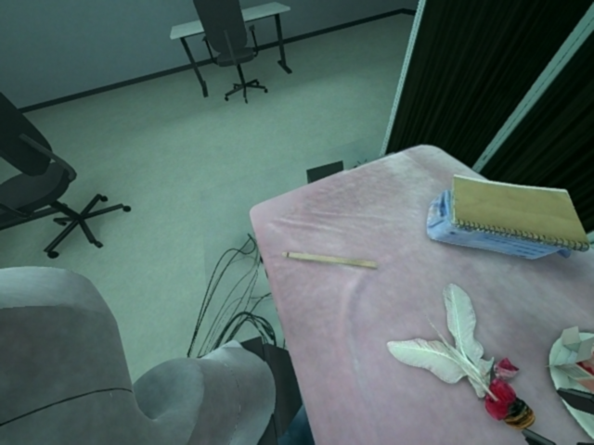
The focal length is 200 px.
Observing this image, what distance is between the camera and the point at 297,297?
461 millimetres

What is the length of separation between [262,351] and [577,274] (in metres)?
0.67

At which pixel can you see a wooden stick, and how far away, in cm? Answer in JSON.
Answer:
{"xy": [368, 264], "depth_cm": 47.3}

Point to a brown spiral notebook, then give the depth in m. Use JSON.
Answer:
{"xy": [484, 199], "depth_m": 0.431}

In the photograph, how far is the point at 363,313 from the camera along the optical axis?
0.42 metres

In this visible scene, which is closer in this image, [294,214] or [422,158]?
[294,214]

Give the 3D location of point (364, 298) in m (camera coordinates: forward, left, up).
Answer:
(0.440, -0.149, -0.169)

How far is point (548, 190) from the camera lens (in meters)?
0.42

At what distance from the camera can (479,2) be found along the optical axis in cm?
58.6

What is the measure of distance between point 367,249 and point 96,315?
48.6 cm

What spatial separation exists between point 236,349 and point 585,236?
0.67 m

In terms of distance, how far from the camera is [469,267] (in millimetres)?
451

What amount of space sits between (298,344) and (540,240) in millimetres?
499

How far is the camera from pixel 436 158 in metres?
0.67

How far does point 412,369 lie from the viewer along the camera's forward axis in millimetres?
361

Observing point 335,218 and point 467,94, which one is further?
point 467,94

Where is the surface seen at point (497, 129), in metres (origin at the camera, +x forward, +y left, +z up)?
(0.955, -0.965, 0.448)

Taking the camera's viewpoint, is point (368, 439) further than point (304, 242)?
No

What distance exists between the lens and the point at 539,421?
30.7cm

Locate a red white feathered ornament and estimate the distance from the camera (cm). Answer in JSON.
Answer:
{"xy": [496, 407], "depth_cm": 29.9}

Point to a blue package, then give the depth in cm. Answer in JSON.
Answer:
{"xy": [444, 229], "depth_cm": 44.2}
